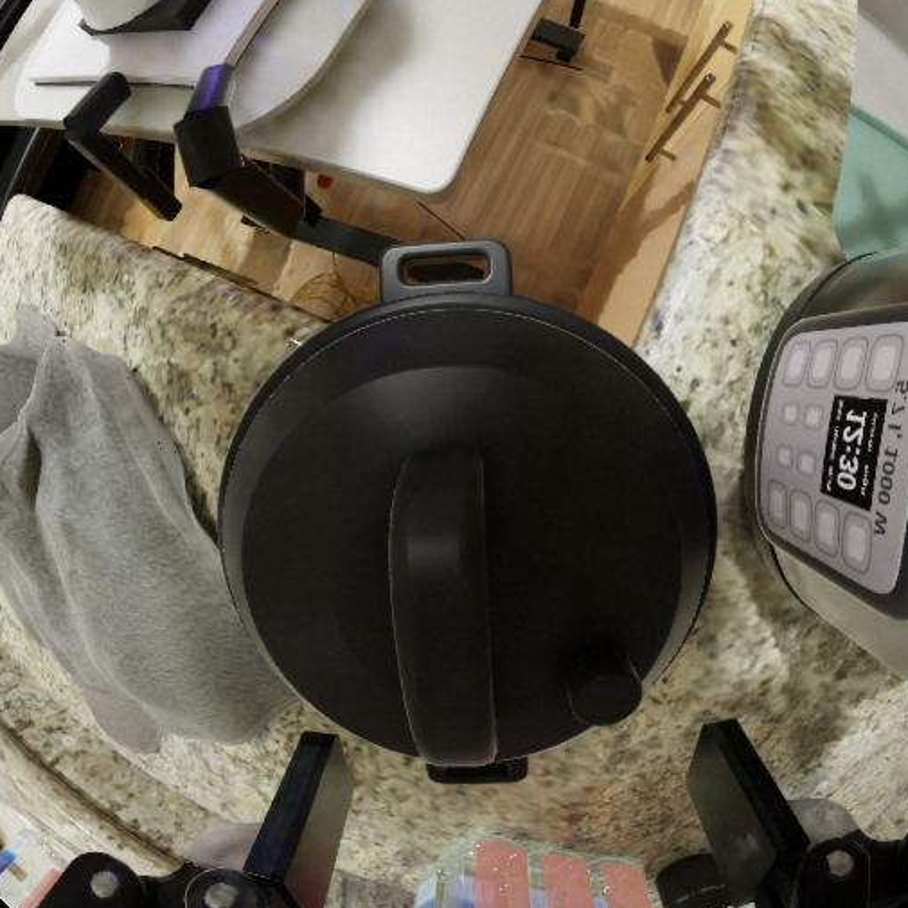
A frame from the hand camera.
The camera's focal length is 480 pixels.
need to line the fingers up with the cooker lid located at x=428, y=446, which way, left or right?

left

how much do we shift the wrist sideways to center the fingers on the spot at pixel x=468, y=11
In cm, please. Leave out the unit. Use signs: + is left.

1.9

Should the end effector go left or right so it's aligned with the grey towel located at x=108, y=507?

left

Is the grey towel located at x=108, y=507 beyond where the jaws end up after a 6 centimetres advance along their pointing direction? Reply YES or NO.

YES.

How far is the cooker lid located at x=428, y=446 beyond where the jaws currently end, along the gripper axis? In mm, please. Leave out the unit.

98

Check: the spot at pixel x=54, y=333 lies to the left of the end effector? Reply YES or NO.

YES.

